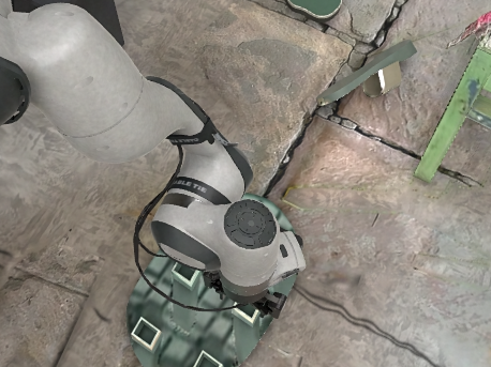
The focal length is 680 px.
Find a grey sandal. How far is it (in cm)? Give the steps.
Location: (385, 64)
Endpoints: (361, 67), (379, 96)
Span in the image = sqrt((379 - 361)**2 + (96 - 67)**2) = 34 px
Physical span ~ 7.3 cm
Distance from the camera = focal length * physical span / span in the image = 680 * 7.3 / 34 = 146.0 cm
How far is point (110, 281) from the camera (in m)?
1.270
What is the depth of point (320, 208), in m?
1.372
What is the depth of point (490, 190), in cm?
142.7
